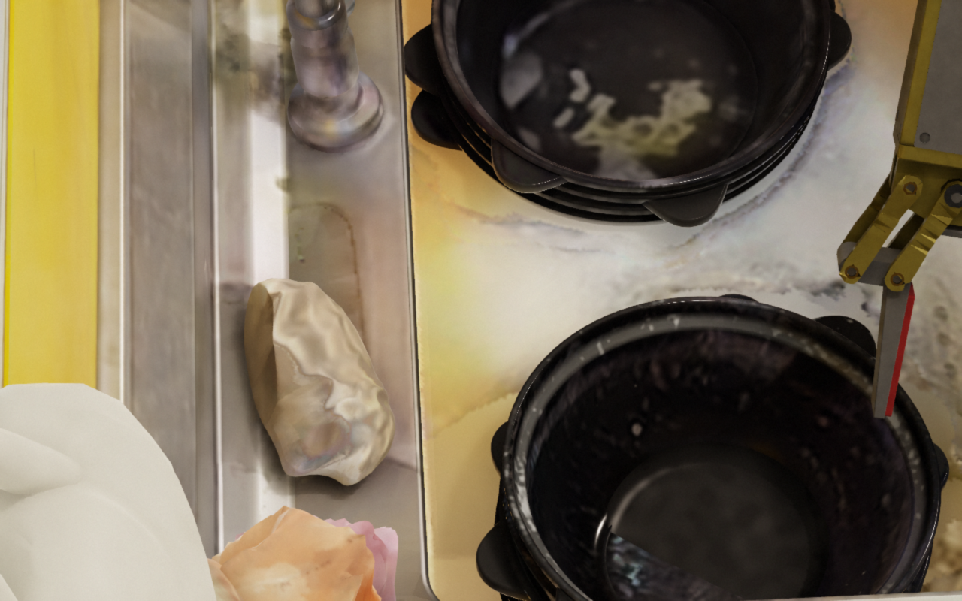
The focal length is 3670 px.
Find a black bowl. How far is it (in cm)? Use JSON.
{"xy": [781, 412], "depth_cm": 171.3}
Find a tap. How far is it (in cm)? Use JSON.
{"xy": [346, 101], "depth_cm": 157.4}
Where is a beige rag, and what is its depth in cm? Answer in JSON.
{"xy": [346, 439], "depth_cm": 147.8}
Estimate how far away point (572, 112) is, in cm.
184.2
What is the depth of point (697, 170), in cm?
176.8
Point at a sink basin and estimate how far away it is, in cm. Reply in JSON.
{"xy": [412, 321], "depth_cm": 154.3}
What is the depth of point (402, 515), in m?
1.496
